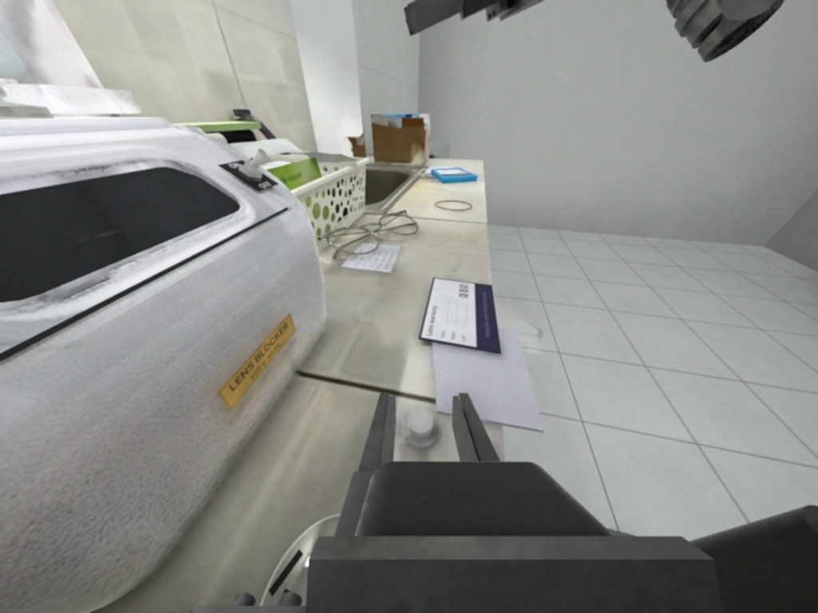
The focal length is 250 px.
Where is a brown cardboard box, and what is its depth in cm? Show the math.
Pixel: (388, 144)
Opposite edges: (372, 139), (429, 139)
Size in pixels = 429 − 372 = 57 px
True size ≈ 17.9 cm
Distance = focal length × true size / size in pixels = 250 × 17.9 / 57 = 78.5 cm
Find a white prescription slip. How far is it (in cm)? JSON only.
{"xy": [389, 252], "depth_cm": 29.1}
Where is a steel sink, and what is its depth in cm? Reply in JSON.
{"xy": [396, 177], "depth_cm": 74.1}
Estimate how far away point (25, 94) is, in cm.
10.8
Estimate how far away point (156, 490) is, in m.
0.076
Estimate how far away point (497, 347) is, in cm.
16.9
